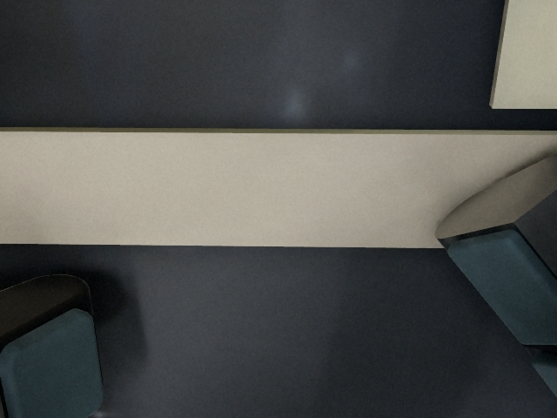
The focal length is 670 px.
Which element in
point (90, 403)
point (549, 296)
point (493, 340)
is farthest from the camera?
point (493, 340)

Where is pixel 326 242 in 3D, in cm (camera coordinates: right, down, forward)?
(0.9, 0.7, 13.2)

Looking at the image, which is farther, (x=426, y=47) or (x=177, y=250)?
(x=177, y=250)

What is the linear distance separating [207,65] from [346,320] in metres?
0.062

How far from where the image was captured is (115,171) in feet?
0.411

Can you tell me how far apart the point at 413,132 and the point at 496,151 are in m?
0.015

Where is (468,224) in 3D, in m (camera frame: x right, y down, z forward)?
(0.032, 0.003, 0.113)

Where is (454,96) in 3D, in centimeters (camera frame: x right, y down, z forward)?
(3.1, -2.0, 11.9)

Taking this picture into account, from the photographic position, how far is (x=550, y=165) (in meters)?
0.109

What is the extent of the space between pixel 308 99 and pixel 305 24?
1.3 cm

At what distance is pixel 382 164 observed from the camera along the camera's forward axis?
0.123 meters

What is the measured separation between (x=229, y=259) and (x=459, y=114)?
0.054 m

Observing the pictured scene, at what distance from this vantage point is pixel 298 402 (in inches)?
6.16

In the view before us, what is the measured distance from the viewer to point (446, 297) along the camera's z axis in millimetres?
141

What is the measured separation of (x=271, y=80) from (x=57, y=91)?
3.9 centimetres

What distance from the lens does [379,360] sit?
149 millimetres

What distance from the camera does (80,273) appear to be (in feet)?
0.459

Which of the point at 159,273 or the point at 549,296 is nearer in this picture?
the point at 549,296

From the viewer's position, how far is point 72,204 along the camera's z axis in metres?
0.129

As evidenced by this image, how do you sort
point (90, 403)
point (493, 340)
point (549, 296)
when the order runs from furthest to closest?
point (493, 340)
point (90, 403)
point (549, 296)

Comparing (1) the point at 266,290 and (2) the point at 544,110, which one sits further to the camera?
(1) the point at 266,290

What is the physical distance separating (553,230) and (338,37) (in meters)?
0.047

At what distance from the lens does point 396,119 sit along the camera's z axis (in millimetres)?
122
